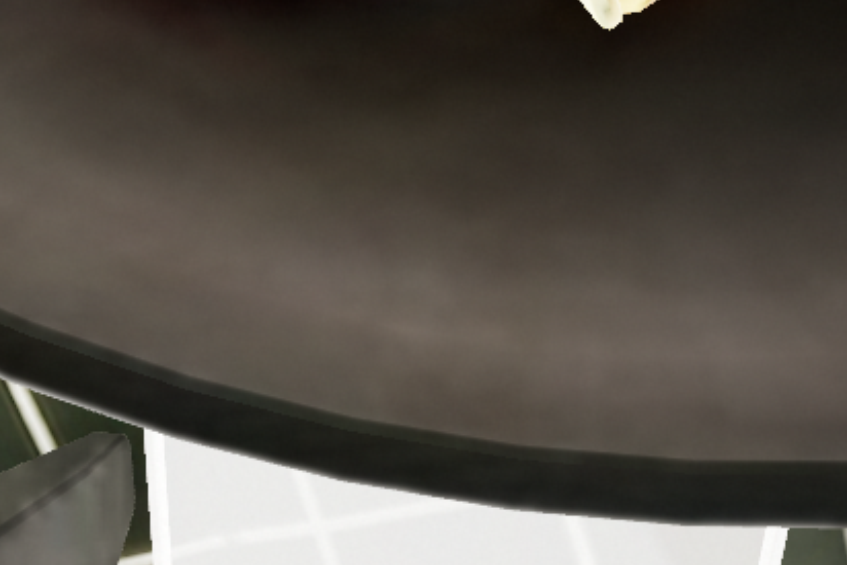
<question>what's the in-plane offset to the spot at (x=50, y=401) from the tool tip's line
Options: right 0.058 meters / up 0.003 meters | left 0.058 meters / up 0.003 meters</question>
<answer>left 0.058 meters / up 0.003 meters</answer>
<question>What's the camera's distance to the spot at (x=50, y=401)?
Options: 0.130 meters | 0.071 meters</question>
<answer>0.130 meters</answer>
